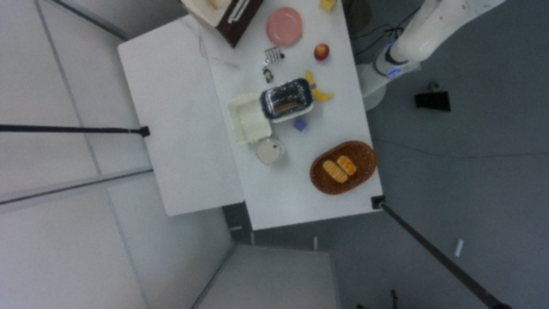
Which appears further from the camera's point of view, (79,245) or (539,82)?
(539,82)

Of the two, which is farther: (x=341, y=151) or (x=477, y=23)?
(x=477, y=23)

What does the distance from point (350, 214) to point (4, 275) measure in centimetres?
141.9

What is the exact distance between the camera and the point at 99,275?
84.1 centimetres

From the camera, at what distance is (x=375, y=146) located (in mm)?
1683

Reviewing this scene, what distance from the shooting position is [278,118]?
34.60 inches

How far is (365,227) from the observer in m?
1.78

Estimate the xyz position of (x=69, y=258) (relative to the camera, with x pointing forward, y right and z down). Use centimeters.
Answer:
(76.1, -86.8, 44.0)

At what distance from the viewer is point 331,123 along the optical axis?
1.01 metres

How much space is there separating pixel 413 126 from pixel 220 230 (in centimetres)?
206.6

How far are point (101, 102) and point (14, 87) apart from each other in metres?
0.33

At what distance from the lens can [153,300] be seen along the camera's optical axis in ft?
3.38

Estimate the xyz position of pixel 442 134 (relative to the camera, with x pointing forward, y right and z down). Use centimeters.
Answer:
(157.7, 146.9, -17.7)

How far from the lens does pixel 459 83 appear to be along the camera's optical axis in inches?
59.67

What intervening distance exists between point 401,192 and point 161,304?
202.6 cm

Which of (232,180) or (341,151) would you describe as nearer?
(341,151)

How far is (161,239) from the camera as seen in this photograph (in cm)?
118.7
